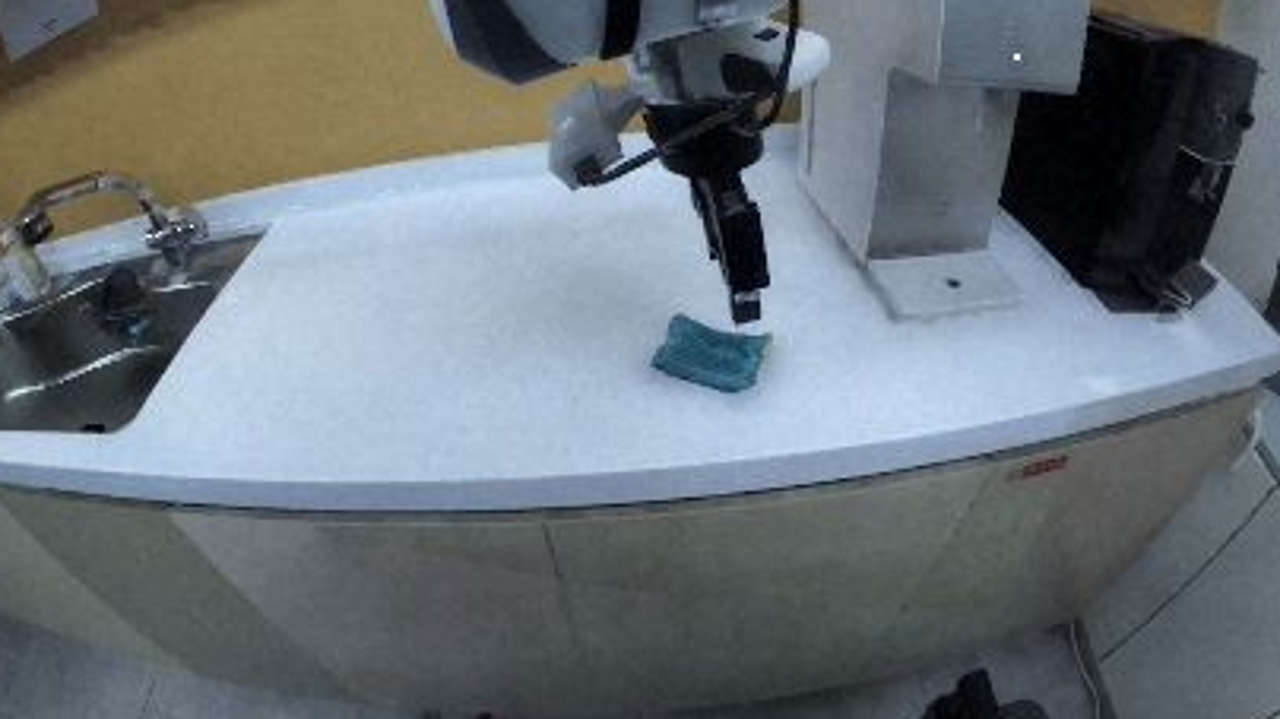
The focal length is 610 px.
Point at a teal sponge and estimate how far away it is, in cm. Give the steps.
Position in the image: (720, 353)
Opposite edges: (665, 345), (759, 365)
Apparent span = sqrt((759 - 665)^2 + (365 - 345)^2) = 96 px
Real span: about 9.1 cm
Depth = focal length * real span / apparent span = 610 * 9.1 / 96 = 57.8 cm
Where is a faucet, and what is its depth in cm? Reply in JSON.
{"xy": [30, 232], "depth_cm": 62.5}
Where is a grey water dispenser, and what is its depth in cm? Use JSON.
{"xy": [939, 109], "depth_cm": 52.4}
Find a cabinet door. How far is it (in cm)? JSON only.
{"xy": [499, 650], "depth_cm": 77.2}
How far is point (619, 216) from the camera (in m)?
0.826
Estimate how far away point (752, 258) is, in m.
0.367
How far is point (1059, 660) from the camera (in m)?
0.876
